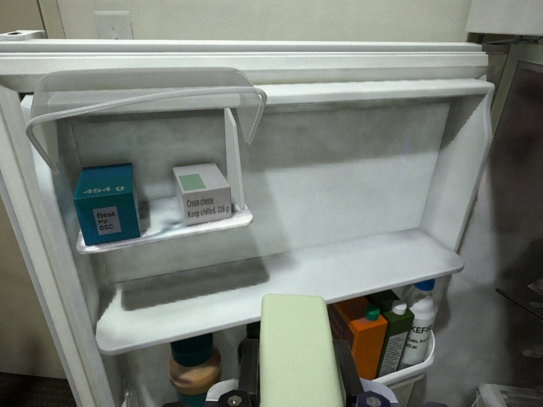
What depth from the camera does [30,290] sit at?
3.713ft

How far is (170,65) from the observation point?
1.351ft

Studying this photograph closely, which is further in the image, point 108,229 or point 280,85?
point 280,85

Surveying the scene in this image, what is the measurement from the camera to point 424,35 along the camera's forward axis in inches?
27.25

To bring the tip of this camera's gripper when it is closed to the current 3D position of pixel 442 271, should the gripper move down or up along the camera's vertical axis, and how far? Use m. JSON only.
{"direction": "down", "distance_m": 0.042}

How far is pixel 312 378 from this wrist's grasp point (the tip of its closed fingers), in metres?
0.026

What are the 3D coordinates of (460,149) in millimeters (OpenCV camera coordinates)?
(325, -93, 612)

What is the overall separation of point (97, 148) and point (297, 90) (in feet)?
0.858

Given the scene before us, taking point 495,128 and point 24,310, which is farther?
point 24,310

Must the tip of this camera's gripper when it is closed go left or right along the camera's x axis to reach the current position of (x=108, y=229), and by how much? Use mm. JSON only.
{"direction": "left", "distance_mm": 192}

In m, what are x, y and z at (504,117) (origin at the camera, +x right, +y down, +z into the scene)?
(0.414, -0.153, 0.633)

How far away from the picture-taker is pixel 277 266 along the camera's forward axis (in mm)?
606

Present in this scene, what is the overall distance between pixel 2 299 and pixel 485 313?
1.420m

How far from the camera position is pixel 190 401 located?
588 millimetres

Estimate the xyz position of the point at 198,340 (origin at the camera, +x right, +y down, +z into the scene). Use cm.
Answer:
(-11.8, 22.0, 57.2)

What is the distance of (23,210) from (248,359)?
0.403m

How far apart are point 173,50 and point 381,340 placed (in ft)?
1.891

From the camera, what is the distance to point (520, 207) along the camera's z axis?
704 millimetres

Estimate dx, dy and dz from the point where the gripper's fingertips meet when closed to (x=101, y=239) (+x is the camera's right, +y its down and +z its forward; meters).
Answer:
(-0.202, -0.034, 0.226)

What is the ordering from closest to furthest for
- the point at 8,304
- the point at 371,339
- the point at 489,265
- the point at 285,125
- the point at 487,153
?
the point at 285,125 < the point at 487,153 < the point at 371,339 < the point at 489,265 < the point at 8,304

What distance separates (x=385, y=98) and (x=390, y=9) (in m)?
0.296

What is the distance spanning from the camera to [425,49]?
54.0 centimetres

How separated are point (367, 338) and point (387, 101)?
40.3cm

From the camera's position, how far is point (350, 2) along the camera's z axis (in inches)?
26.73

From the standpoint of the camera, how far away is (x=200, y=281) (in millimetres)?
567

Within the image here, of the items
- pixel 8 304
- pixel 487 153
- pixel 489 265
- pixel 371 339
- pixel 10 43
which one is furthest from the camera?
pixel 8 304

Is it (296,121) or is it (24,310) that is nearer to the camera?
(296,121)
